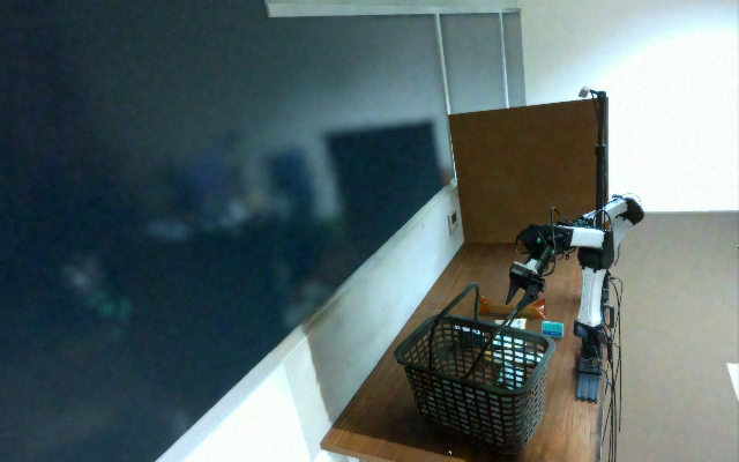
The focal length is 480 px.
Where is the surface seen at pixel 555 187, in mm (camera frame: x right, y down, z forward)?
(990, -230, 2543)

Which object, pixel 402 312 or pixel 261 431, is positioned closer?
pixel 261 431

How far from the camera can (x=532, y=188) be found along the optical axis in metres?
2.60

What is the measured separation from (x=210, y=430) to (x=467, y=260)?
178.6 centimetres

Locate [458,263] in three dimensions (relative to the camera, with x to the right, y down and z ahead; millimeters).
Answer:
(491, 181, 2630)

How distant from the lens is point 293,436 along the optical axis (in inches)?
56.56

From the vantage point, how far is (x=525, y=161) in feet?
8.38

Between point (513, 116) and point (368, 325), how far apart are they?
1.37 m

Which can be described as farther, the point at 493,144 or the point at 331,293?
the point at 493,144

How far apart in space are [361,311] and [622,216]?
1.17 m

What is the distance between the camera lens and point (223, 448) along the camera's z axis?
118.6 centimetres

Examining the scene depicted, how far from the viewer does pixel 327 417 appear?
1.59 metres

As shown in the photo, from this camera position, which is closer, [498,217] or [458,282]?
[458,282]

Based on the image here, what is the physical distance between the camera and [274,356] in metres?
1.40

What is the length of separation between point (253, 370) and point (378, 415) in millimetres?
525

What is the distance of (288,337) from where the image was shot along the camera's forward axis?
145.4 cm

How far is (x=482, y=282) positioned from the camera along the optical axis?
2.38 meters
